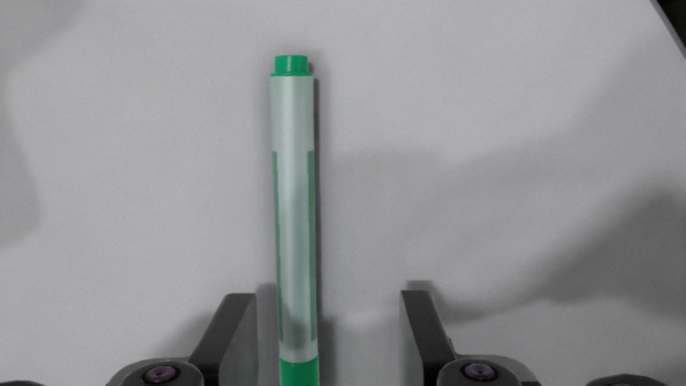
(1) Camera-to-green marker @ x=301, y=252 range, in centimeters?
Solution: 13.0
(2) Work out how far the spot at x=355, y=234 is from the camera's viewpoint. Give it in centimeters.
Solution: 13.9
(3) The spot at x=185, y=215 is how far from the spot at x=555, y=324, in centimeters?
Solution: 10.2
(4) Depth estimate for the spot at x=433, y=270, please. Give it in centimeters.
Solution: 14.1
